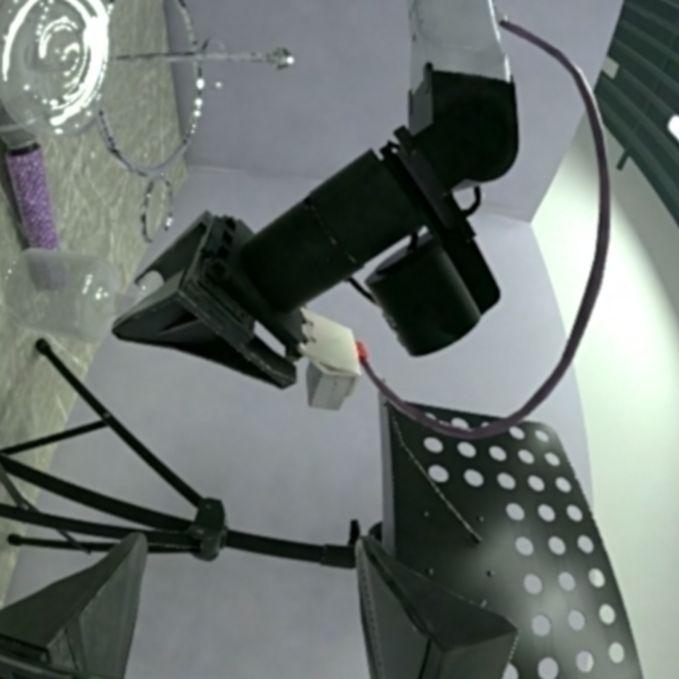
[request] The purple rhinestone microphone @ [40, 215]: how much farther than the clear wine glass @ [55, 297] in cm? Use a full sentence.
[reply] The additional distance from the camera to the purple rhinestone microphone @ [40, 215], beyond the clear wine glass @ [55, 297], is 10.7 centimetres.
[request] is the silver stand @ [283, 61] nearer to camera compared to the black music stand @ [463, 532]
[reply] yes
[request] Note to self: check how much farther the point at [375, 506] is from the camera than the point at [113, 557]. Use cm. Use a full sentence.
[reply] Compared with the point at [113, 557], the point at [375, 506] is farther from the lens by 43.2 centimetres.
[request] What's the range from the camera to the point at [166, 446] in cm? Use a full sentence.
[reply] Relative to the camera, the point at [166, 446] sits at a depth of 53.6 centimetres.
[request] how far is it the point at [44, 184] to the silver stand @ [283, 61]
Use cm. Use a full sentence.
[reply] The silver stand @ [283, 61] lies at a distance from the point at [44, 184] of about 31.2 centimetres.
